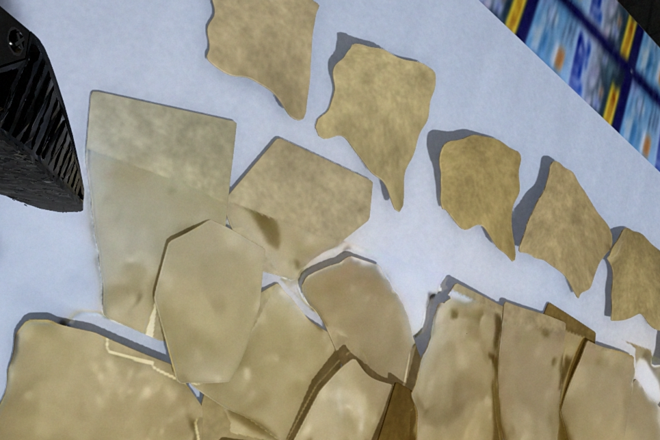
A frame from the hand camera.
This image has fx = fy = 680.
What lateral offset separates the spot at pixel [572, 300] from the gripper's fingertips? Give it in meters. A rough figure will do. Format: JSON Use signs: + is left.
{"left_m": -0.22}
move needed by the fingertips to reach the spot at pixel [71, 378], gripper frame
Give it in meters. A rough figure will do. Format: JSON Positive means left and up and forward.
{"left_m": 0.06, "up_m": -0.01, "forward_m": 0.11}
Quick check: fingertips to the thin flat sheet at pixel [192, 317], along the approach axis, how far? Give it in meters. A rough figure will do. Format: JSON
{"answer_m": 0.14}
gripper pushed 0.23m where it points... still short of the spot at pixel [178, 389]? Format: JSON
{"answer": false}
Hey, is the hand aimed at the thin flat sheet at pixel [192, 317] to within about 0.05m? Format: JSON
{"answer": true}
In camera terms, does the TCP go up or down to point at the spot at pixel [572, 300]? Format: JSON
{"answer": "up"}
How far away along the pointing direction is the spot at pixel [572, 300] from the gripper fingertips? Give it in meters. A rough figure will do. Format: JSON
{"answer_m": 0.34}
